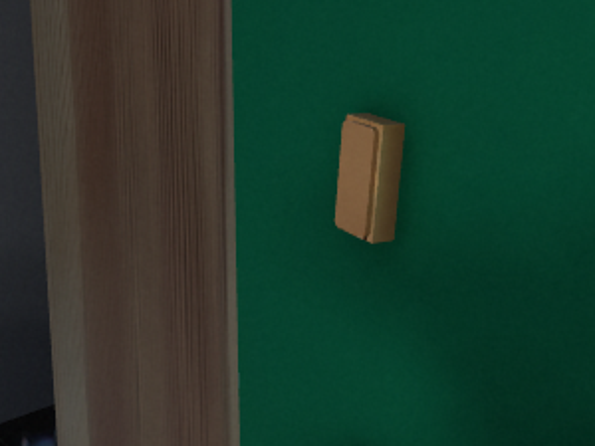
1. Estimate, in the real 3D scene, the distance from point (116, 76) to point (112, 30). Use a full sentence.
distance from point (116, 76) to point (112, 30) is roughly 19 mm
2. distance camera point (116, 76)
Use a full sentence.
The camera sees point (116, 76) at a depth of 416 mm.
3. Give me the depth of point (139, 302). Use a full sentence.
The depth of point (139, 302) is 423 mm.
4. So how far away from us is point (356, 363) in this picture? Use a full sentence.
Looking through the camera, point (356, 363) is about 277 mm away.
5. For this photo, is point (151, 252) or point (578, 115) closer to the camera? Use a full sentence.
Comparing point (151, 252) and point (578, 115), the smaller distance from the camera belongs to point (578, 115).
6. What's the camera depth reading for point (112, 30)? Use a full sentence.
The camera depth at point (112, 30) is 414 mm.
